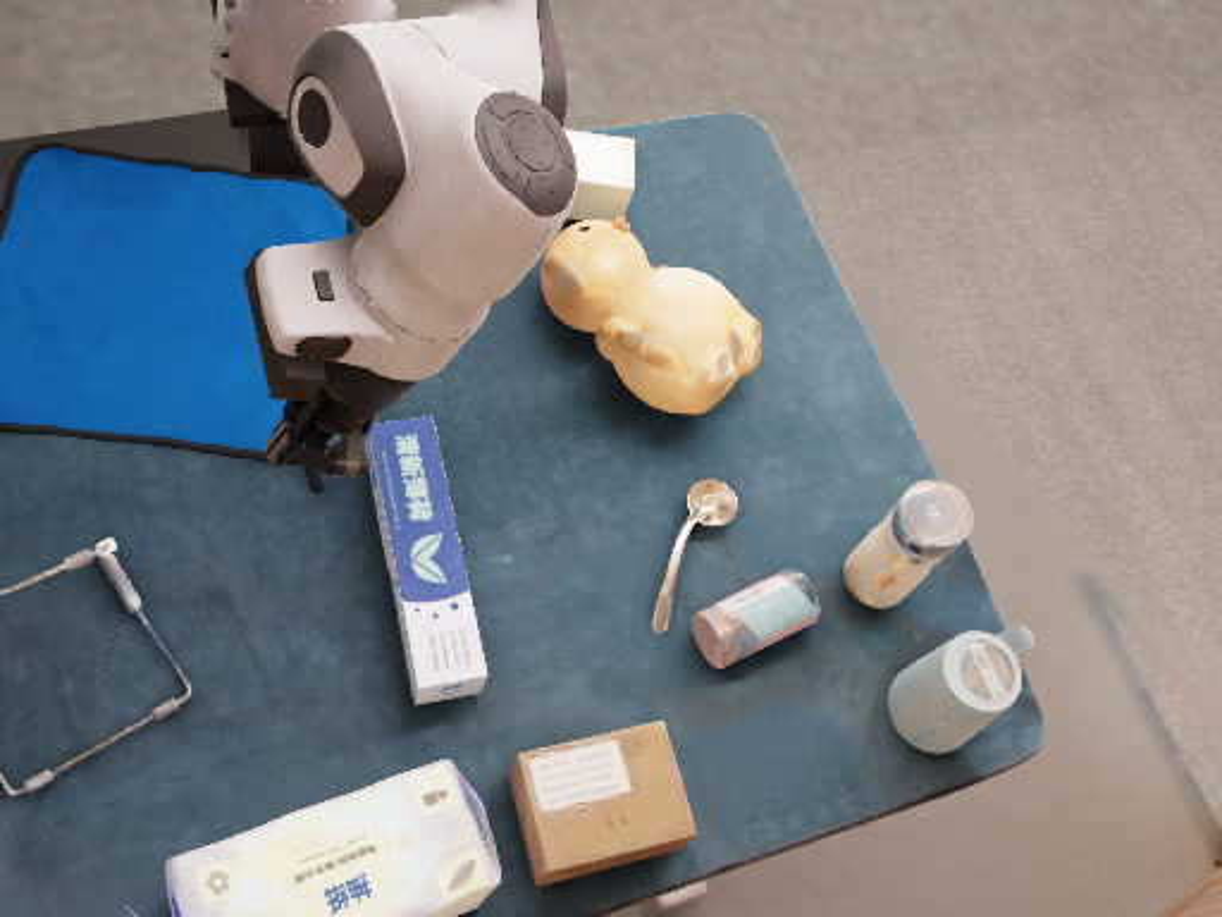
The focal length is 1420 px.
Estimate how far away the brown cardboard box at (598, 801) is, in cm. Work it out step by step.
Real size ≈ 12.5 cm
Edge pixels: (520, 821), (682, 781)
Size in the image = √((682 - 520)² + (821 - 781)²) = 167 px
Depth = focal length × real size / size in the image = 1420 × 12.5 / 167 = 106.3 cm
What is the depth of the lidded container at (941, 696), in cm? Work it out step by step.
Real size ≈ 13.3 cm
Edge pixels: (897, 730), (1033, 640)
Size in the image = √((1033 - 897)² + (730 - 640)²) = 163 px
Depth = focal length × real size / size in the image = 1420 × 13.3 / 163 = 115.9 cm
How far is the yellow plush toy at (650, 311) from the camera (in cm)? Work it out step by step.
Real size ≈ 19.9 cm
Edge pixels: (568, 229), (727, 388)
Size in the image = √((727 - 568)² + (388 - 229)²) = 225 px
Depth = focal length × real size / size in the image = 1420 × 19.9 / 225 = 125.6 cm
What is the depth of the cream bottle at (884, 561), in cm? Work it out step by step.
Real size ≈ 5.8 cm
Edge pixels: (862, 539), (912, 589)
Size in the image = √((912 - 862)² + (589 - 539)²) = 71 px
Depth = focal length × real size / size in the image = 1420 × 5.8 / 71 = 116.0 cm
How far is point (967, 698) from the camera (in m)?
1.092
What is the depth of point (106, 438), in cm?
116.1
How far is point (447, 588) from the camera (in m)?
1.113
